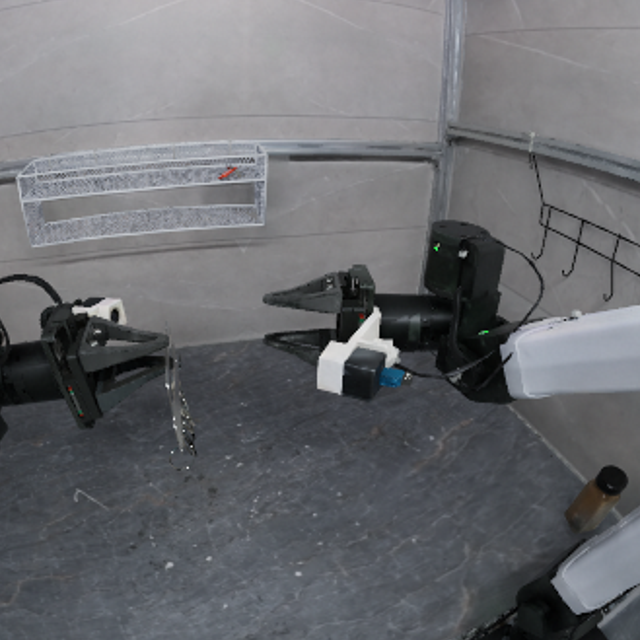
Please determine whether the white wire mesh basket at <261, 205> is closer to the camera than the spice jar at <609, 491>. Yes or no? no
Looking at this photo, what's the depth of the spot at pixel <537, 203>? 26.3 inches
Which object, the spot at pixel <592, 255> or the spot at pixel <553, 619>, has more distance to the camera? the spot at pixel <592, 255>
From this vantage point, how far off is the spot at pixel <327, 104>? 30.0 inches
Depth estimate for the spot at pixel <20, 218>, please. 26.3 inches
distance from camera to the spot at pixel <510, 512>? 21.1 inches
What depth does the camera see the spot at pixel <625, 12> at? 15.0 inches
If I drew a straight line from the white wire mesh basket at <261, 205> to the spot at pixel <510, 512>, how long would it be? 25.7 inches
